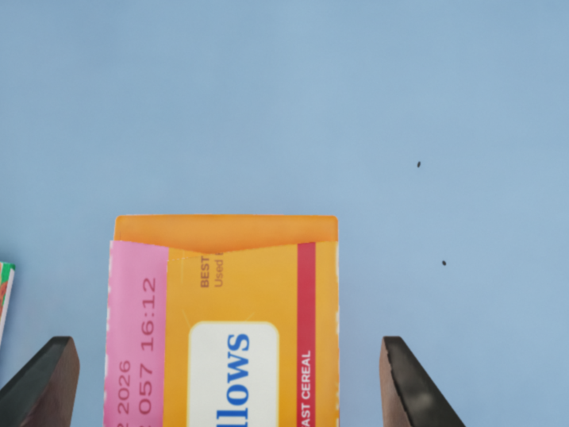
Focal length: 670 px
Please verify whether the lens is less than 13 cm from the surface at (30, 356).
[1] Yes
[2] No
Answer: [2] No
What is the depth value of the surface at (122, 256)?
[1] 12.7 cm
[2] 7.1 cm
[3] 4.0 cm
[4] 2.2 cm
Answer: [1] 12.7 cm
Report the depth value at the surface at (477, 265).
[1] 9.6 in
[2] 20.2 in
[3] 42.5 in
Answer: [1] 9.6 in
